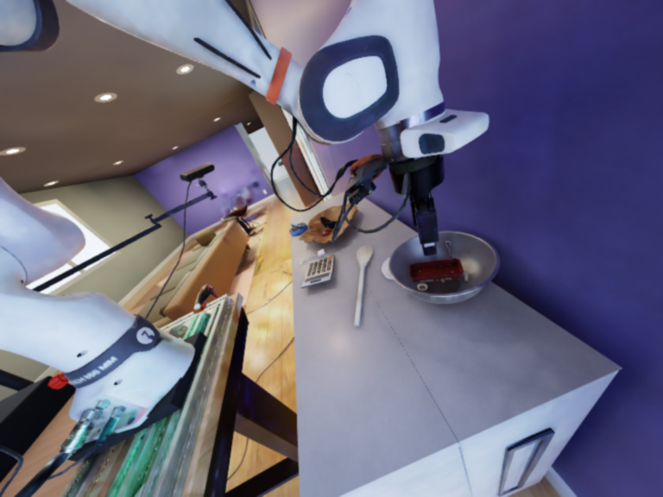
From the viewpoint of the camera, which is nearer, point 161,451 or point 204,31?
point 204,31

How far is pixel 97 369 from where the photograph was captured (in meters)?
0.325

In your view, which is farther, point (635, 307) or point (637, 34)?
point (635, 307)

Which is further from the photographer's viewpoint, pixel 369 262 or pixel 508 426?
pixel 369 262

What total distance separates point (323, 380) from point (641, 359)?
441 millimetres

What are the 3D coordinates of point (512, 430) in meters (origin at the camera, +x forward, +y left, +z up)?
(0.274, -0.256, -0.258)

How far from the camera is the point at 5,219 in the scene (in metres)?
0.267

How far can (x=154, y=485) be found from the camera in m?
0.294

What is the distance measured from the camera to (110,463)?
1.223 feet

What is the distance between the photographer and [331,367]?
384 millimetres

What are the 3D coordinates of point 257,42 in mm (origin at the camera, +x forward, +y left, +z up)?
(255, 97, 271)

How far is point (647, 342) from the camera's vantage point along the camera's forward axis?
0.232 meters

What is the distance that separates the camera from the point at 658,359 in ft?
0.756

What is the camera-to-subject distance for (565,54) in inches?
7.34

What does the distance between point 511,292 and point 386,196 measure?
49.6cm

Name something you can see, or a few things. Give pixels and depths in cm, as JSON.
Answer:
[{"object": "red container", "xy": [454, 267], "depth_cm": 41.7}, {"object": "grey calculator", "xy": [312, 276], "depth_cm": 62.6}, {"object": "wooden spoon", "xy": [365, 252], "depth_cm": 63.7}]

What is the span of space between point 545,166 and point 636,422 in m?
0.409

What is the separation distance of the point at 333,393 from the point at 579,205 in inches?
17.32
